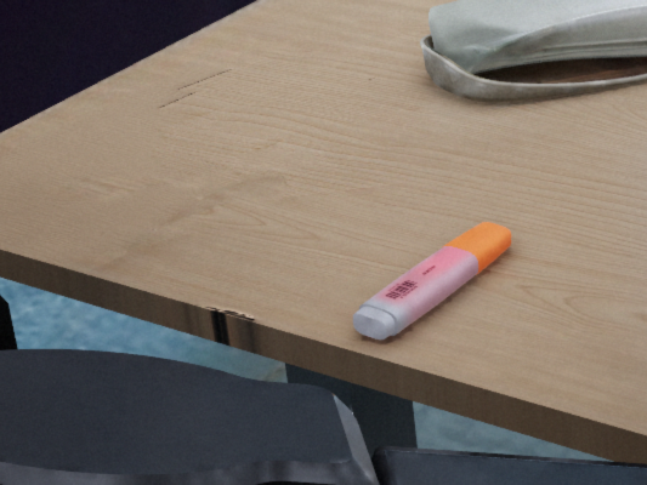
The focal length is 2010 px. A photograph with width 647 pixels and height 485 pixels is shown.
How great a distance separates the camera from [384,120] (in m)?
1.304

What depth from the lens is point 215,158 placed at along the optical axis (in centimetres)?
127.9

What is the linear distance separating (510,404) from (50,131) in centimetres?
48.6

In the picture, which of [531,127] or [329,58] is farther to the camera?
[329,58]

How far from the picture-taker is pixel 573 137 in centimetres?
124.7

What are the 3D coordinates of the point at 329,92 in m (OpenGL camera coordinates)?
(0.004, 0.101, -1.358)

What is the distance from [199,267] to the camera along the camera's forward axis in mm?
1142

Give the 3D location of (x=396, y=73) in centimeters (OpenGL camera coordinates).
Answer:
(5.0, 11.6, -137.6)

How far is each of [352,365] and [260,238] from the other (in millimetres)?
152

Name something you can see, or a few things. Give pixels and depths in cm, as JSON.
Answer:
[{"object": "pink highlighter", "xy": [461, 262], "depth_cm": 108.0}]

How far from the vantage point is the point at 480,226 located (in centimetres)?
111.6

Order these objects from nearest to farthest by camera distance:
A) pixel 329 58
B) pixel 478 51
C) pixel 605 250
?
pixel 605 250, pixel 478 51, pixel 329 58

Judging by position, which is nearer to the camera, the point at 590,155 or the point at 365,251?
the point at 365,251

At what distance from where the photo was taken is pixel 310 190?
1.219 meters

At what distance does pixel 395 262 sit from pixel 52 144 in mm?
312

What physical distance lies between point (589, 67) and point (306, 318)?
14.06 inches

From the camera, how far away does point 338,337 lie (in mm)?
1050

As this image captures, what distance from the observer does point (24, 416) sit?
1.675 feet
